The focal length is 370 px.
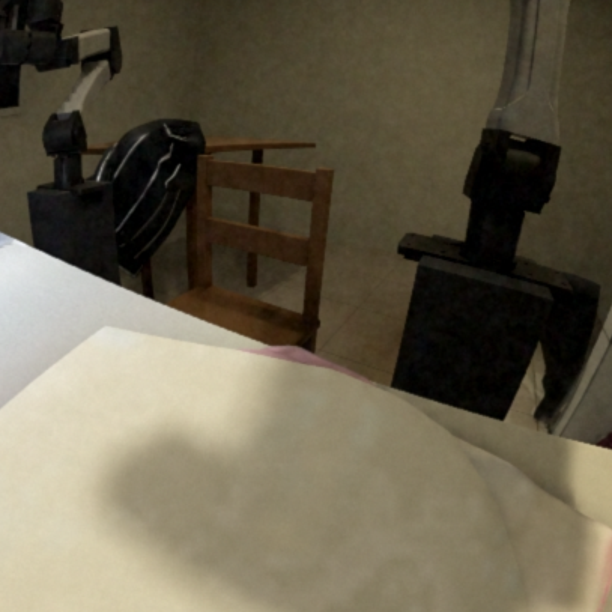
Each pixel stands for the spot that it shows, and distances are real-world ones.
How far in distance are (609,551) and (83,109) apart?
89.8cm

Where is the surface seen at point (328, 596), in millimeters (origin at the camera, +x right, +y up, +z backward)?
(3, -69, -70)

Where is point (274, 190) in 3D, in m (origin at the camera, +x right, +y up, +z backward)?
(-0.068, 0.240, -0.753)

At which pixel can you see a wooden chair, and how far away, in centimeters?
(217, 304), 87.6 centimeters

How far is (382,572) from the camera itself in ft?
0.249

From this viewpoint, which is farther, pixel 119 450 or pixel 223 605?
pixel 119 450

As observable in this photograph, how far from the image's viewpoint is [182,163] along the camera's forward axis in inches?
36.12

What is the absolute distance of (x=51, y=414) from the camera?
11.2 cm

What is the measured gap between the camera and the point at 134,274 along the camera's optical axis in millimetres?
924

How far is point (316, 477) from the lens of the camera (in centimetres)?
10.4

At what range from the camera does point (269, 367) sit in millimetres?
152

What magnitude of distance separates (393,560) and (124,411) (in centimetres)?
10.0

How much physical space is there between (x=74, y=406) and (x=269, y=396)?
0.076 meters

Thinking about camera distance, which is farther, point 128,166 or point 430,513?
point 128,166

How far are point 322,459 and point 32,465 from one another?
0.315 feet

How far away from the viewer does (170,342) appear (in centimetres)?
16.4

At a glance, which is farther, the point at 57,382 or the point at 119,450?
the point at 57,382

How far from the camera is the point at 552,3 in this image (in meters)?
0.206
